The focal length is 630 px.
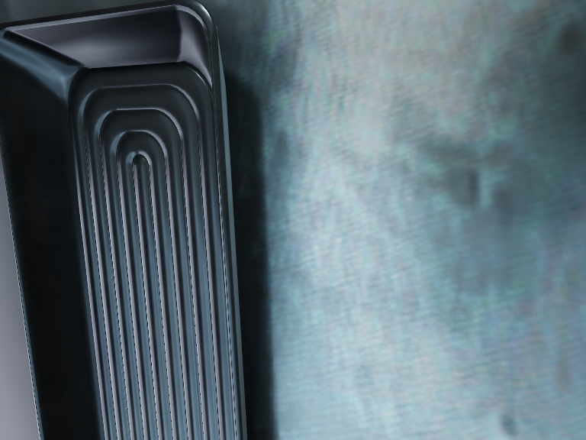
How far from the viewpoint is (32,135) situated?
231mm

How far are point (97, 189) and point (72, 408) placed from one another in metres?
0.091

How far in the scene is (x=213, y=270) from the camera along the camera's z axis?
212 millimetres

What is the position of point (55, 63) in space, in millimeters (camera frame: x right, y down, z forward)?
(-85, -56, 225)

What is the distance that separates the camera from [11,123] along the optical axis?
0.744 ft

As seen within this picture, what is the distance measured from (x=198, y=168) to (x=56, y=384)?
11.2cm

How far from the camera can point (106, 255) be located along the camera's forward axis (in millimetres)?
237

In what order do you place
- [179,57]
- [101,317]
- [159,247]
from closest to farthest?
1. [179,57]
2. [159,247]
3. [101,317]

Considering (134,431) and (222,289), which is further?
(134,431)

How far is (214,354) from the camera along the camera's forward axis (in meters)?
0.220

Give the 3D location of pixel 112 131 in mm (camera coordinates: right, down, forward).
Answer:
(-64, -31, 222)

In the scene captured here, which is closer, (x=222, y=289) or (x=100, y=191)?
(x=222, y=289)

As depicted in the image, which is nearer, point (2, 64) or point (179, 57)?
point (179, 57)

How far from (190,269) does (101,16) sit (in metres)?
0.086

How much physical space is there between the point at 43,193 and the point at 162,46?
78 mm

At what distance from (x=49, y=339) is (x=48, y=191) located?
0.190 ft

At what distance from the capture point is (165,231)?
219 millimetres

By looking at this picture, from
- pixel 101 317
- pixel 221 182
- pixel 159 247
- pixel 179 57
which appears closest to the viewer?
pixel 221 182

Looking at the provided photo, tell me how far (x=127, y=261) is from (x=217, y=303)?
0.042m

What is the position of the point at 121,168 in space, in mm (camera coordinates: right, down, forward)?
(-61, -18, 224)

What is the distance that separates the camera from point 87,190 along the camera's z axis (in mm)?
236

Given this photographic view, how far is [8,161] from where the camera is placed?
0.228 meters

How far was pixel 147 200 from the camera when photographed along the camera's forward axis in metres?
0.221
